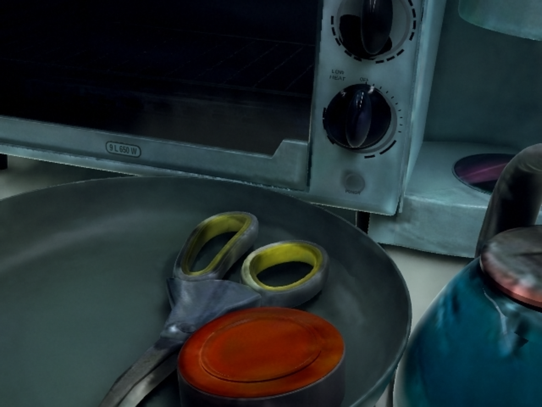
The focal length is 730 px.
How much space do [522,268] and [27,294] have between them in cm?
25.3

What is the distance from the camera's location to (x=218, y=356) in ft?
1.023

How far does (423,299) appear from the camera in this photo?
0.409m

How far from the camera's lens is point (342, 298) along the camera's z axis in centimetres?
39.1

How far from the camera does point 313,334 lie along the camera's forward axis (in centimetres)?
32.3

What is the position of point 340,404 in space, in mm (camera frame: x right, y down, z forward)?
(29, 86, 309)

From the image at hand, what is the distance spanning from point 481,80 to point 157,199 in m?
0.239

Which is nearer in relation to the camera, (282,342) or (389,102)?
(282,342)

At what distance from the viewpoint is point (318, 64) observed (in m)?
0.420

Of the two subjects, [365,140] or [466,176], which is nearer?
[365,140]

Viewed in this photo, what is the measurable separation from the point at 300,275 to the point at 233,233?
5.7 cm

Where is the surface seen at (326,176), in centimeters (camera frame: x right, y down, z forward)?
(3.3, -1.6, 43.5)

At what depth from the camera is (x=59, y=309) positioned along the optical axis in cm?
37.7

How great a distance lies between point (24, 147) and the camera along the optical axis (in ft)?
1.614

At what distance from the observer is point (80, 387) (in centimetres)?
32.3

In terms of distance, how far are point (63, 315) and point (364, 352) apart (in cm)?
15.4

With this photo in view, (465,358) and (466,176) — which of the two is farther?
(466,176)
